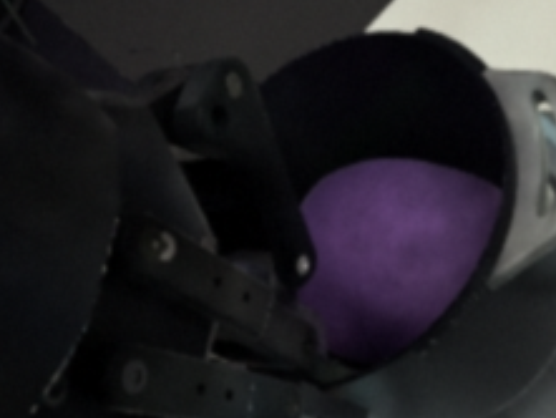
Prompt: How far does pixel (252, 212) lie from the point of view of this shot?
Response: About 21 cm.

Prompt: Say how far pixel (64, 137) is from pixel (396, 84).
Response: About 17 cm.

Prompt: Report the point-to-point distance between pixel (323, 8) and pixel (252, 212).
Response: About 180 cm.

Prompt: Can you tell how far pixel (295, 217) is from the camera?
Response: About 20 cm.

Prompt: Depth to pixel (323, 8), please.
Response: About 194 cm.

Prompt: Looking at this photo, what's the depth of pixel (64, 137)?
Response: About 12 cm.

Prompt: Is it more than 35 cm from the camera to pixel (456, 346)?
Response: No.

